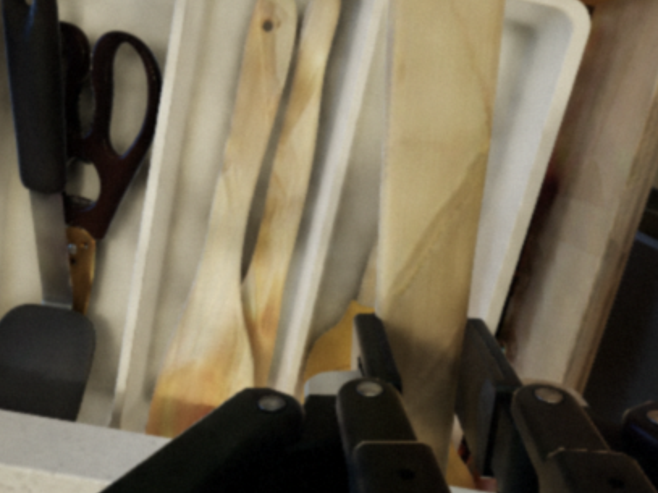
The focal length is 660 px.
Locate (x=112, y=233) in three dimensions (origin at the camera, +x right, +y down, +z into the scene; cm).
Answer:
(-12.6, -0.8, 37.9)

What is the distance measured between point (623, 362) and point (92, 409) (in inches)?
11.51

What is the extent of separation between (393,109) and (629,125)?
19.9 cm

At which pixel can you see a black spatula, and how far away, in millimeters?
(47,349), 363 millimeters

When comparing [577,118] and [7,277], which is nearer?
[577,118]

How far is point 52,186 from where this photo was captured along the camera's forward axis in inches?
13.42

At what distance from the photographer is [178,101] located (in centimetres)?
33.4

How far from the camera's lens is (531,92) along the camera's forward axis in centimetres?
35.3

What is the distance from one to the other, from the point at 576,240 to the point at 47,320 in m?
0.288

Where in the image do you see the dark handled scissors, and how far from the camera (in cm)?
(112, 176), 34.7 cm

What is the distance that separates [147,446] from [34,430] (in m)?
0.047

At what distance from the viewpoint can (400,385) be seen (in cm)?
13.2

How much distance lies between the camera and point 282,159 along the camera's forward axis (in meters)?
0.366

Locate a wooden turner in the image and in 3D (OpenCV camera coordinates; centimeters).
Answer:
(283, 228), at (-2.6, -1.0, 37.6)

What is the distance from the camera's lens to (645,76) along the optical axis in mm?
299

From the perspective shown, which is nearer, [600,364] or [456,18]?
[456,18]

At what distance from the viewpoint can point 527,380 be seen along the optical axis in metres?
0.141

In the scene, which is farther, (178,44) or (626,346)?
(626,346)

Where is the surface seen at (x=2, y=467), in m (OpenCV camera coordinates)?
(-0.124, 0.084, 0.243)

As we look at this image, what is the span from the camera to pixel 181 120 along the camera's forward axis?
0.350m
